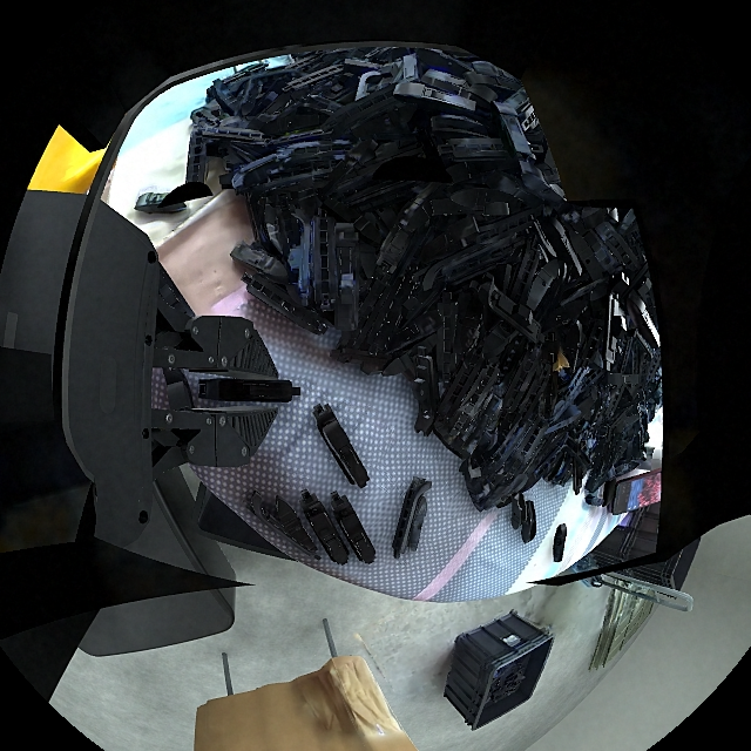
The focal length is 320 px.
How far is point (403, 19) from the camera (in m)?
0.02
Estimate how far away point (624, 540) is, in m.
1.15
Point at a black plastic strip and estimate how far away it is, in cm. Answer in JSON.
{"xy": [330, 418], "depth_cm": 24.0}
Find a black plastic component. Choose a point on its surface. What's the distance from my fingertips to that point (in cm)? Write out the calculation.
Where the fingertips would meet: pixel (259, 393), depth ≈ 20.3 cm
Black plastic component: pixel (358, 475), depth ≈ 23.5 cm
Ahead = object depth − fingertip depth = 23.5 − 20.3 = 3.2 cm
Right of the fingertips ≈ 6.4 cm
Down from the fingertips ≈ 6.5 cm
Distance = √(ahead² + right² + down²) = √(3.2² + 6.4² + 6.5²) = 9.7 cm
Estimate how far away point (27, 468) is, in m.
0.01
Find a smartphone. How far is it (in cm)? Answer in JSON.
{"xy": [640, 496], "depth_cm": 37.0}
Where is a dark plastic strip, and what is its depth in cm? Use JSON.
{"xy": [406, 509], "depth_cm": 25.8}
